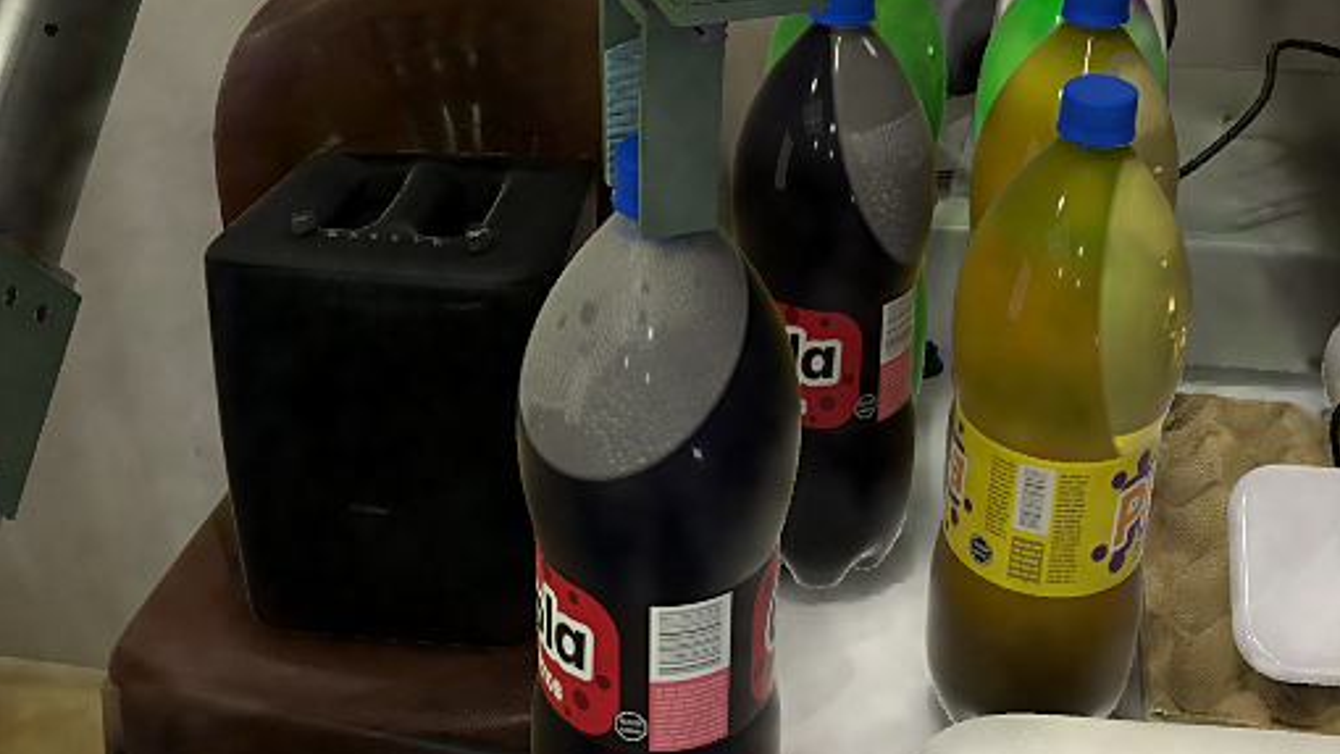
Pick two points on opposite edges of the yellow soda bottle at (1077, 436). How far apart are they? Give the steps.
Actual span ≈ 8.6 cm
Edges: (953, 425), (1158, 444)
Span in the image = √((1158 - 953)² + (444 - 425)²) = 206 px
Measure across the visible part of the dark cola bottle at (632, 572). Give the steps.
Actual span ≈ 8.5 cm
Edges: (536, 572), (777, 572)
Span in the image = 777 - 536 = 241 px
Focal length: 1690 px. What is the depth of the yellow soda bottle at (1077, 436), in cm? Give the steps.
Distance from the camera = focal length · actual span / span in the image = 1690 · 8.6 / 206 = 70.6 cm
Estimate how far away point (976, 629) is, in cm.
75.6
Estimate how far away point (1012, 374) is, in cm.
68.3
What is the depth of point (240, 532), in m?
1.291
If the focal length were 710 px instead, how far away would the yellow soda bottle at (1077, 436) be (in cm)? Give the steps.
Distance from the camera = focal length · actual span / span in the image = 710 · 8.6 / 206 = 29.6 cm
